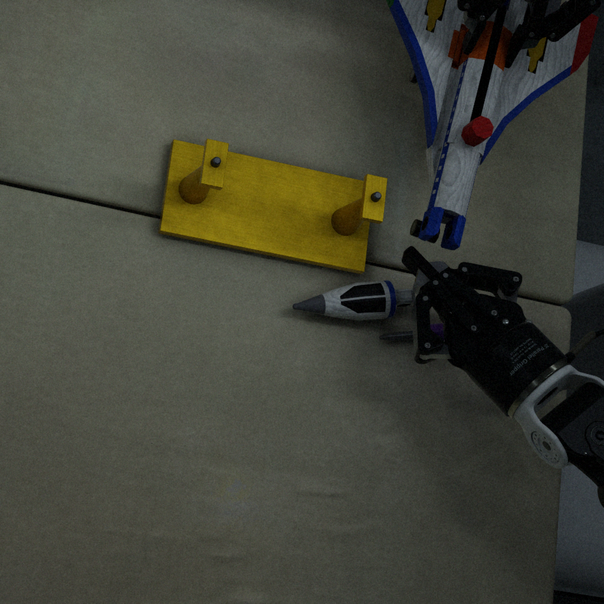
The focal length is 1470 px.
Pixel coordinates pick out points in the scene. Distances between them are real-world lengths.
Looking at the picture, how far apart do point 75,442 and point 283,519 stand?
20.1 cm

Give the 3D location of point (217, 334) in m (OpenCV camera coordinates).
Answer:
(-0.077, 0.030, 1.359)

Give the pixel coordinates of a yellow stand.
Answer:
(244, 186)

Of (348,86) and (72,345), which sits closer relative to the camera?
(72,345)

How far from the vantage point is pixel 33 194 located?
4.377 feet

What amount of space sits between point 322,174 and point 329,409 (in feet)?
0.74

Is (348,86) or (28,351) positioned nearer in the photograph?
(28,351)

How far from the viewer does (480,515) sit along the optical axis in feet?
4.59

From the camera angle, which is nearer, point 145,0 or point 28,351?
point 28,351

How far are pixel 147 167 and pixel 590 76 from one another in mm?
1431

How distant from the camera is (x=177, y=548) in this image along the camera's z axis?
4.281ft

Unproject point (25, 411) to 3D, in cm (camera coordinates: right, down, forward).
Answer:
(-24.2, 9.6, 129.0)

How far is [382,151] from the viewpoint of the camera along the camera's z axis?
1450mm

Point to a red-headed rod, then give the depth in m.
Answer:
[485,128], 1.315 m

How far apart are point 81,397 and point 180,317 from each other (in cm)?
11.9

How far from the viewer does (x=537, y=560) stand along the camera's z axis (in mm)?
1406

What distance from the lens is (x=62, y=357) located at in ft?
4.30

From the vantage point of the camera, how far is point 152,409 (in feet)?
4.35

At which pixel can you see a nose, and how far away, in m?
(348, 297), 1.370 m

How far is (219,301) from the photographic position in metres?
1.37

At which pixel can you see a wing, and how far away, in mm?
(435,63), 1376 mm
